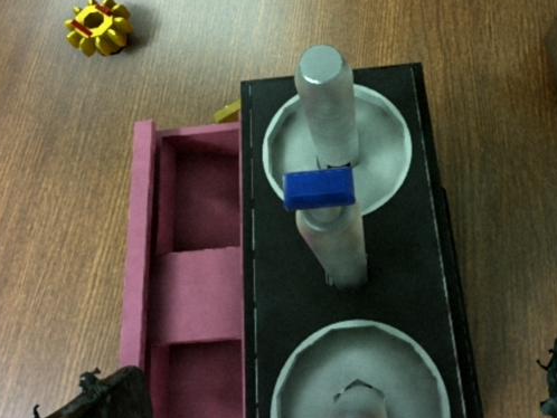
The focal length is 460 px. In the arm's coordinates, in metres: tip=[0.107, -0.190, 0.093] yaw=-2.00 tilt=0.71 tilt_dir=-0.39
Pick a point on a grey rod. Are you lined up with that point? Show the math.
Grey rod: pixel (338, 107)
Going straight down, the gripper lands at: (354, 369)
Offset right in the picture ~ 0.002 m
Offset up in the picture ~ 0.053 m
Picture right, in the arm's axes = (cos(yaw), sin(yaw)) = (cos(-2.00), sin(-2.00)) = (-0.416, -0.909)
Picture up, in the arm's axes = (-sin(yaw), cos(yaw)) = (0.909, -0.416)
Move = offset right * picture right + offset up * picture up = 0.002 * (-0.416, -0.909) + 0.053 * (0.909, -0.416) = (0.047, -0.024) m
New position = tip + move = (0.107, -0.190) + (0.047, -0.024) = (0.154, -0.214) m
Distance to move = sqrt(0.047**2 + (-0.024)**2) = 0.053 m
Lined up (within 0.02 m)? 0.053 >= 0.02, so no
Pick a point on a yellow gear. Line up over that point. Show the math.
Yellow gear: pixel (106, 17)
Going straight down, the gripper lands at: (354, 369)
Offset right in the picture ~ -0.139 m
Offset up in the picture ~ 0.203 m
Picture right, in the arm's axes = (cos(yaw), sin(yaw)) = (cos(-2.00), sin(-2.00)) = (-0.416, -0.909)
Picture up, in the arm's axes = (-sin(yaw), cos(yaw)) = (0.909, -0.416)
Move = offset right * picture right + offset up * picture up = -0.139 * (-0.416, -0.909) + 0.203 * (0.909, -0.416) = (0.242, 0.042) m
New position = tip + move = (0.107, -0.190) + (0.242, 0.042) = (0.349, -0.148) m
Distance to move = sqrt(0.242**2 + 0.042**2) = 0.246 m
Lined up before moving (within 0.02 m)? 0.246 >= 0.02, so no
